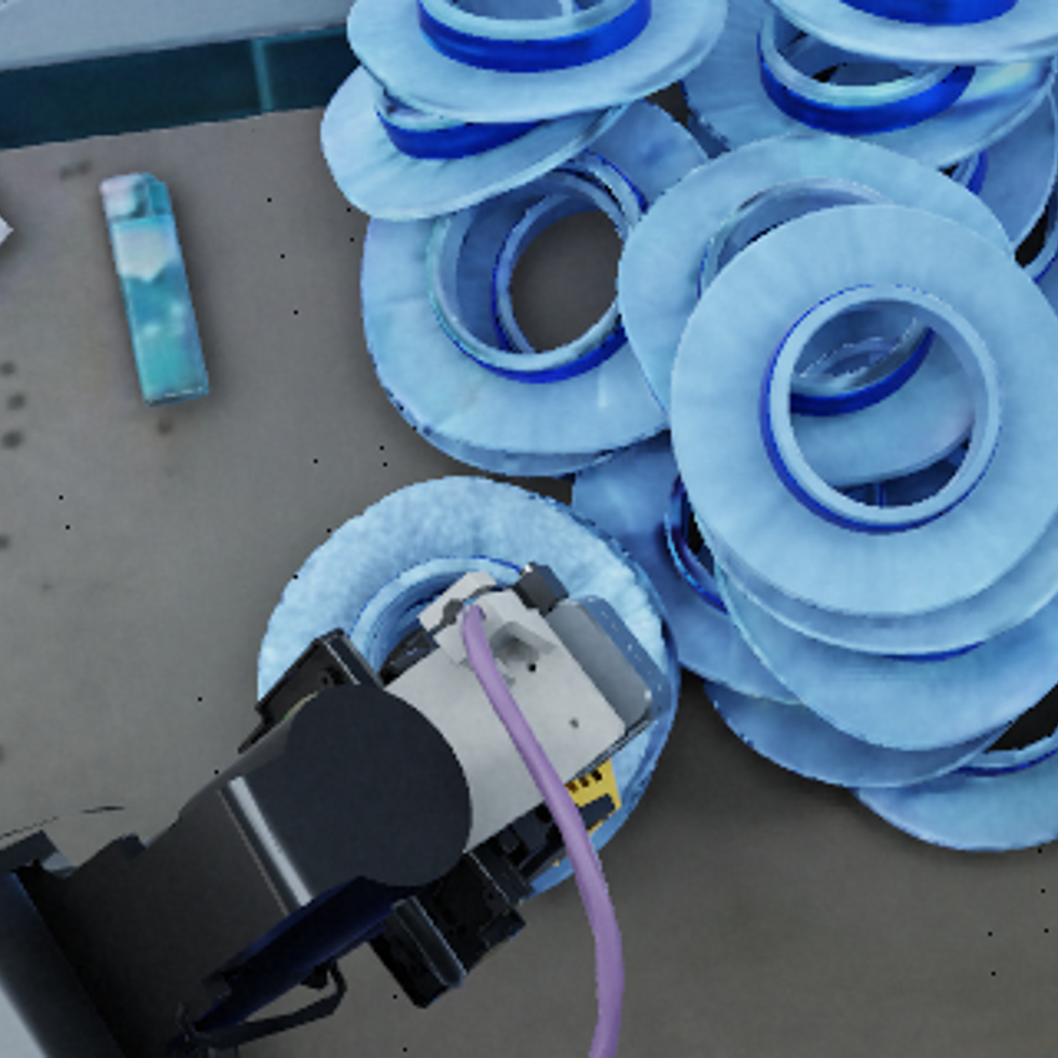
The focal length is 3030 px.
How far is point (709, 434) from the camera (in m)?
0.97
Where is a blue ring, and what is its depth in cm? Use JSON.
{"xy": [451, 61], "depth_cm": 102.3}
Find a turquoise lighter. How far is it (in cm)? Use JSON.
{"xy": [176, 378], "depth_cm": 107.0}
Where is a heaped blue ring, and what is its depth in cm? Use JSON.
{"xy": [1016, 328], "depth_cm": 98.0}
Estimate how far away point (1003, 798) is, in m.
1.06
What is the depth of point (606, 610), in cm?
86.6
